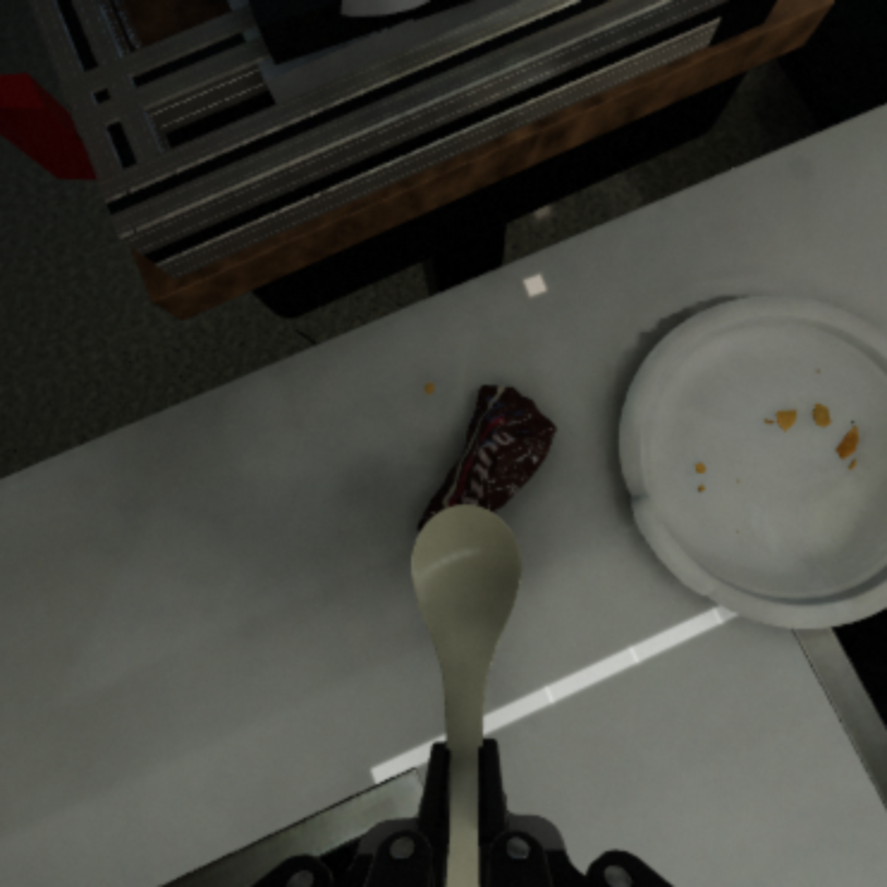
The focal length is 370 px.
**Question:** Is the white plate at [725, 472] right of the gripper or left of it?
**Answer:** right

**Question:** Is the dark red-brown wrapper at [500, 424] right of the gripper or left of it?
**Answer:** right

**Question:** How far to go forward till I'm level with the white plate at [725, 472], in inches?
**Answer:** 1.9 in.

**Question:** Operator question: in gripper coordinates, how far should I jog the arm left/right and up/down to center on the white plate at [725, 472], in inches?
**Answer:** Right by 4.9 in; up by 3.9 in.

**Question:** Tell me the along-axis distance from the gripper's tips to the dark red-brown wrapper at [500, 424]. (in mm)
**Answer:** 36 mm.

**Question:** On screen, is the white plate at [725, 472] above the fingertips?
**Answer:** Yes.

